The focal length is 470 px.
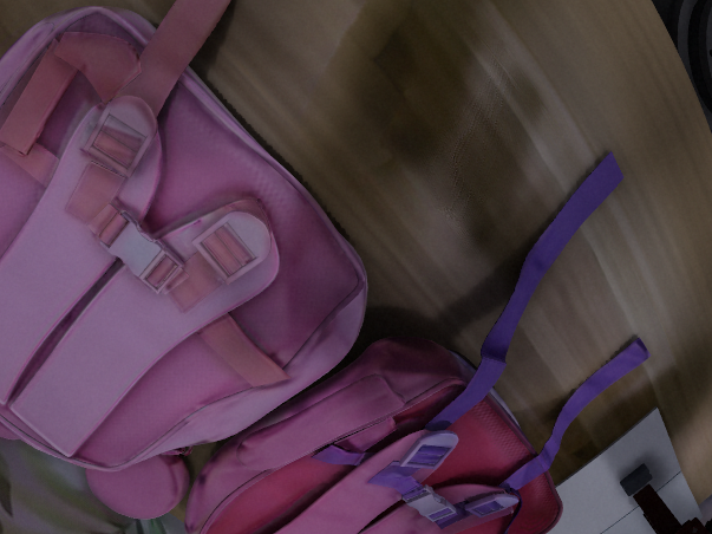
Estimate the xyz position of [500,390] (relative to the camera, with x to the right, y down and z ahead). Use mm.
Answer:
(120, 101, 370)

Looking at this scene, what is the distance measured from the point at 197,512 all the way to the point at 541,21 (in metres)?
0.441

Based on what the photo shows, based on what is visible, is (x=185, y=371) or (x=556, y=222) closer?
(x=185, y=371)

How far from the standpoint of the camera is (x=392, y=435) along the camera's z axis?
314 millimetres

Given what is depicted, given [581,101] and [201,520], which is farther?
[201,520]

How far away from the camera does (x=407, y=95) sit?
0.286m

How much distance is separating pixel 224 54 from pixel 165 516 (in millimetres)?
431

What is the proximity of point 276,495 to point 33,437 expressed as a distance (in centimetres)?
20.2

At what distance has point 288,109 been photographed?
11.09 inches

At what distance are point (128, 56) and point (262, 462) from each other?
0.272 meters

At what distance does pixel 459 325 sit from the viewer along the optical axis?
34.5 centimetres

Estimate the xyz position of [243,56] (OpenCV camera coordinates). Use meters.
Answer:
(-0.068, -0.131, 0.267)

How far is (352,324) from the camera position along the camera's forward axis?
11.47 inches

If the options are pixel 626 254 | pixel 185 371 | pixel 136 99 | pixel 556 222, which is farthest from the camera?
pixel 626 254

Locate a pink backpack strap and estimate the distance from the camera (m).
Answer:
(195, 13), 0.234 m

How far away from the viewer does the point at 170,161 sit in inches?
9.93

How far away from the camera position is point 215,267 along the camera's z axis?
25.0cm

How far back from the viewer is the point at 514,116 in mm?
296
